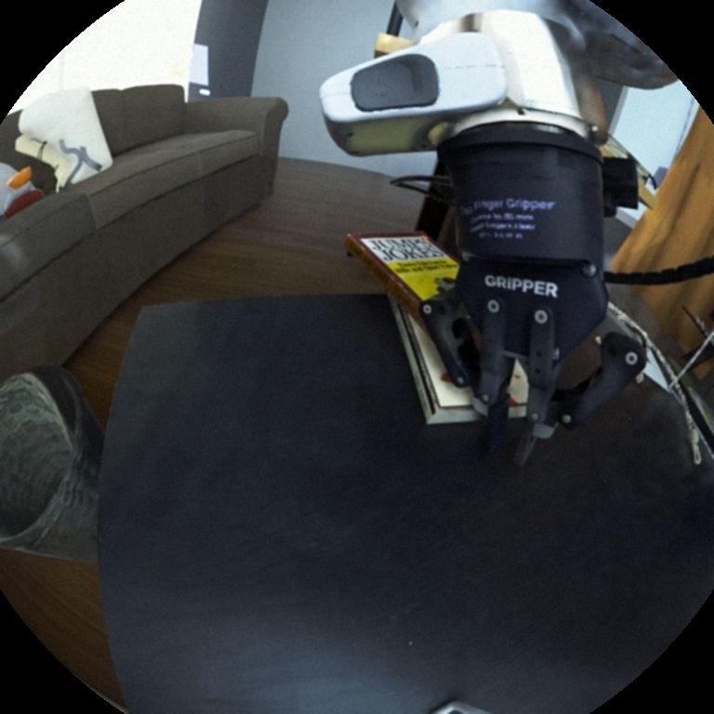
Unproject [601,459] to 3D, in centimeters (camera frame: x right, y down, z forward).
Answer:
(22.0, 9.3, 18.9)

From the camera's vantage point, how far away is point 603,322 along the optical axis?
97 mm

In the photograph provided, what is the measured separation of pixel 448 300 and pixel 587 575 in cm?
21.7

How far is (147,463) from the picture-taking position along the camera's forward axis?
129mm

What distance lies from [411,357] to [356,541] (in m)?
0.136

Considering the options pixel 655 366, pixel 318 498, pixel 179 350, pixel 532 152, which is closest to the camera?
pixel 532 152

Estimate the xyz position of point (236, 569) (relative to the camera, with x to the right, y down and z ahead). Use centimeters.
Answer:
(-5.7, 10.1, 10.6)

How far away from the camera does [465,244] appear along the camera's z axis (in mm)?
115

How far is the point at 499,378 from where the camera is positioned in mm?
150

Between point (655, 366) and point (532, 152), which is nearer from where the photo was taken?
point (532, 152)

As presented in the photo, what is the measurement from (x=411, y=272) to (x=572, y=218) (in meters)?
0.183

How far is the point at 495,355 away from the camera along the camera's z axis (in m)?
0.140

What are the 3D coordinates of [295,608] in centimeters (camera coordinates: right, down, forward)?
(-2.9, 11.7, 9.9)

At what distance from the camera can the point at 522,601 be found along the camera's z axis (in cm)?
10.8

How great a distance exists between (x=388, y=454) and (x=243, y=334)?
136mm

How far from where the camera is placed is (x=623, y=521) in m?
0.146

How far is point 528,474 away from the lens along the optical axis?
17.1cm

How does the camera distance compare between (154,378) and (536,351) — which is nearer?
(536,351)

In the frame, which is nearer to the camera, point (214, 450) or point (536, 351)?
point (536, 351)

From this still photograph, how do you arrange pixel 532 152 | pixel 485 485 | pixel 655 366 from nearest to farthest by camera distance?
pixel 532 152 < pixel 485 485 < pixel 655 366

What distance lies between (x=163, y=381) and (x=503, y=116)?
0.230 meters

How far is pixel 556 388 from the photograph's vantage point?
13.7 cm

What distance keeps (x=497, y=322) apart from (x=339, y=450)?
11.1 cm
